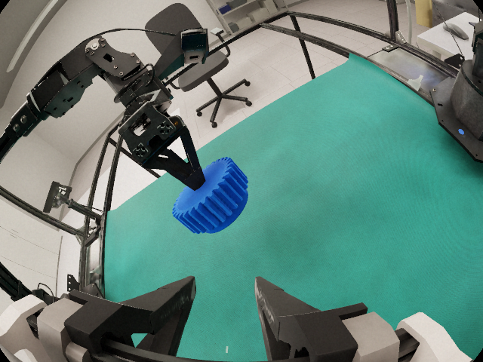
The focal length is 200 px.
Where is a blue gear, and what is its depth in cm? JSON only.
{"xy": [220, 192], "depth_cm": 19.9}
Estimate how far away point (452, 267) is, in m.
0.14
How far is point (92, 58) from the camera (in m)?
0.15
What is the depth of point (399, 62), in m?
0.34
